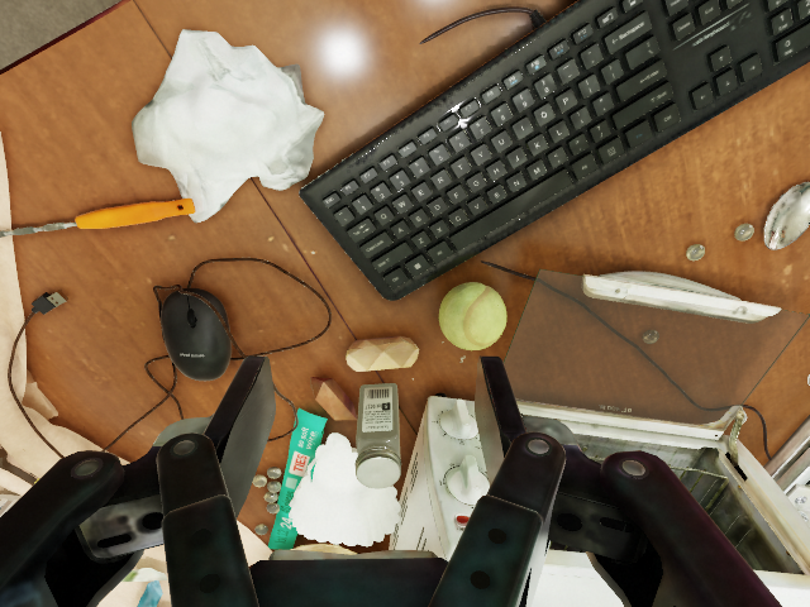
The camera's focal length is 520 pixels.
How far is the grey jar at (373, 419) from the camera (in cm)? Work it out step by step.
Physical span ≈ 4.2 cm
Opposite edges: (356, 419), (398, 419)
Apparent span = 398 − 356 = 42 px
Distance from the camera = focal length × physical span / apparent span = 520 × 4.2 / 42 = 52.0 cm
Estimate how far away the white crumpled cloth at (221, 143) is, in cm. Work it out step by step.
Physical span ≈ 13.4 cm
Opposite edges: (192, 198), (268, 60)
Apparent span = √((268 − 192)² + (198 − 60)²) = 158 px
Distance from the camera = focal length × physical span / apparent span = 520 × 13.4 / 158 = 44.1 cm
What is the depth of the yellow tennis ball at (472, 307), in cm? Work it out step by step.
Physical span ≈ 6.3 cm
Opposite edges: (472, 282), (472, 350)
Apparent span = 350 − 282 = 68 px
Distance from the camera = focal length × physical span / apparent span = 520 × 6.3 / 68 = 48.2 cm
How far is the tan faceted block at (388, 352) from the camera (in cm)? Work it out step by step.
Physical span ≈ 7.3 cm
Opposite edges: (345, 356), (418, 350)
Apparent span = √((418 − 345)² + (356 − 350)²) = 73 px
Distance from the camera = focal length × physical span / apparent span = 520 × 7.3 / 73 = 52.0 cm
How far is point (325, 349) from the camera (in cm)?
54.2
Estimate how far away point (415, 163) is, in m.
0.421
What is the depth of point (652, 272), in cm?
50.7
